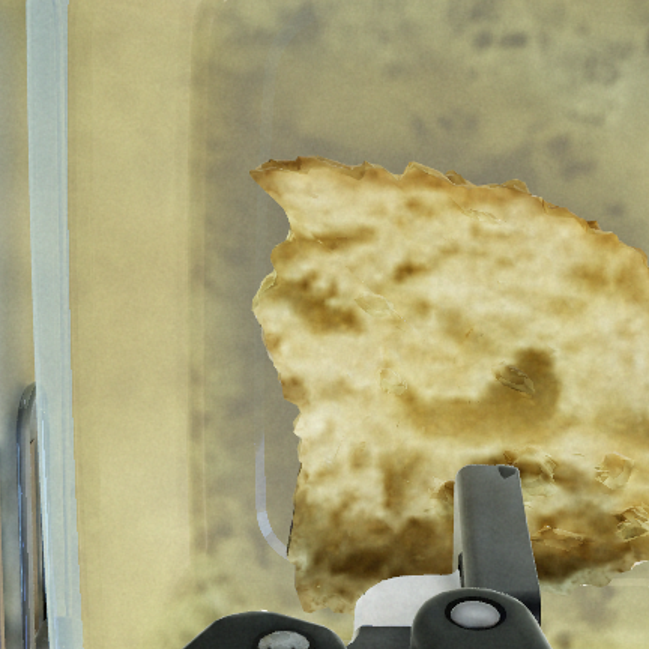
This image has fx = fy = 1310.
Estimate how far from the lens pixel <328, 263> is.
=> 0.227 m
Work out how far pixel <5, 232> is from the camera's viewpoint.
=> 0.191 m
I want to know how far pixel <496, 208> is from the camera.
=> 0.224 m
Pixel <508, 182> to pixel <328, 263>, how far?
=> 0.034 m
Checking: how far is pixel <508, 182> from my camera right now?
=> 0.228 m
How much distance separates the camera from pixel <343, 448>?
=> 0.236 m
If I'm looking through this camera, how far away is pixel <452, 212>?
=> 0.225 m
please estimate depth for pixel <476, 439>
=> 0.235 m
